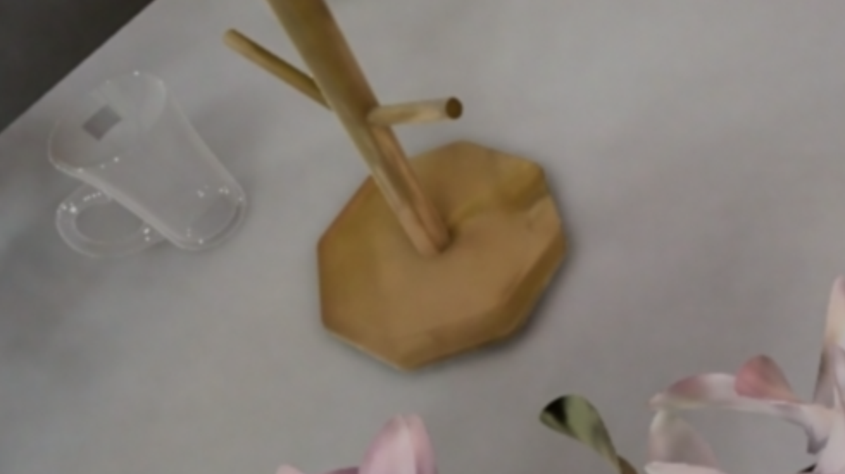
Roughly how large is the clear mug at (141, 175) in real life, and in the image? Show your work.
Real size: about 10.1 cm
Edge pixels: (60, 232), (198, 136)
Size in the image = sqrt((198 - 60)^2 + (232 - 136)^2) = 168 px
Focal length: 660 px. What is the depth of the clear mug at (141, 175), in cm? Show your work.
Depth = focal length * real size / size in the image = 660 * 10.1 / 168 = 39.7 cm
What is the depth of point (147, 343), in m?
0.441
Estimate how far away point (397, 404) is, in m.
0.374
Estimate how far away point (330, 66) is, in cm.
28.5
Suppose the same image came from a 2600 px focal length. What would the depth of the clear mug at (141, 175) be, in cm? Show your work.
Depth = focal length * real size / size in the image = 2600 * 10.1 / 168 = 156.3 cm
